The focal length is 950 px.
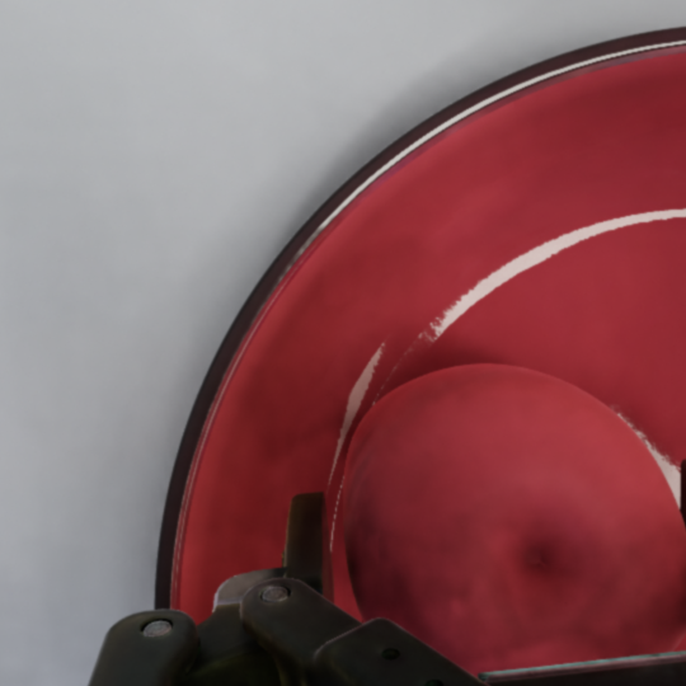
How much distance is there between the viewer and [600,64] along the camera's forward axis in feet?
0.637

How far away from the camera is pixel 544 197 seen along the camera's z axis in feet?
0.732

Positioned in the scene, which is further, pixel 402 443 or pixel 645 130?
pixel 645 130

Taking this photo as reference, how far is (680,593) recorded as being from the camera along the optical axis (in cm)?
16.5

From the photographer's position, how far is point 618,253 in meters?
0.228

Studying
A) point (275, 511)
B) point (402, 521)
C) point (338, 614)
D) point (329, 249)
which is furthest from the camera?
point (275, 511)

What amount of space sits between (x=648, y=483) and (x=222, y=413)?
0.085 metres

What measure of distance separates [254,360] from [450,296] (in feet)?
0.180

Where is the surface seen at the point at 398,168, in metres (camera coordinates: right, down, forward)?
(0.011, -0.036, 0.195)

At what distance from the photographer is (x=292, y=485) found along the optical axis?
22.3 centimetres

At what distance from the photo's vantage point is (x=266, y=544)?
22.0cm

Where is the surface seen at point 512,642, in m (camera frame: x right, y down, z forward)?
(0.029, 0.051, 0.162)

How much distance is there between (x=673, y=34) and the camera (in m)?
0.193

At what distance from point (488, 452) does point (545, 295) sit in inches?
3.00

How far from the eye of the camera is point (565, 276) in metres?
0.228

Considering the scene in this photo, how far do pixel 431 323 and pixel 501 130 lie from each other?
5.0 cm

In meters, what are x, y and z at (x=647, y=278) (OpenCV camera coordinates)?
(0.073, -0.015, 0.228)

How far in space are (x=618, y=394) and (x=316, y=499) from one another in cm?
8.3

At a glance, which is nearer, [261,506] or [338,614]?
[338,614]

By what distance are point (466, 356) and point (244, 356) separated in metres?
0.060

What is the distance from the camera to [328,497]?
0.228m

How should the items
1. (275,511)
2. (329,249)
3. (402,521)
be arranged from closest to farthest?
(402,521)
(329,249)
(275,511)
